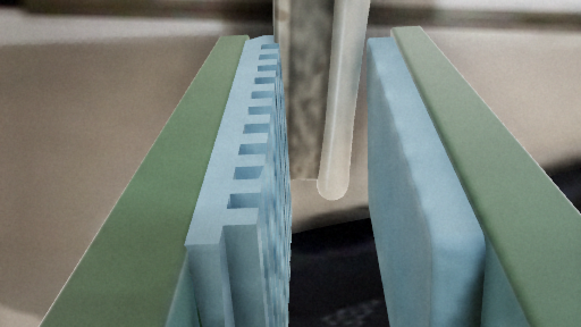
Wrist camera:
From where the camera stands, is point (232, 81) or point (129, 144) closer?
Point (232, 81)
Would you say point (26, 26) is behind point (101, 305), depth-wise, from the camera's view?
Yes
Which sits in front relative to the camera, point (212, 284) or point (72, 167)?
Point (212, 284)
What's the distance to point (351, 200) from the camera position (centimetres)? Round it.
~12 cm
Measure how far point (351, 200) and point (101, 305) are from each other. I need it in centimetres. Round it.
~9 cm
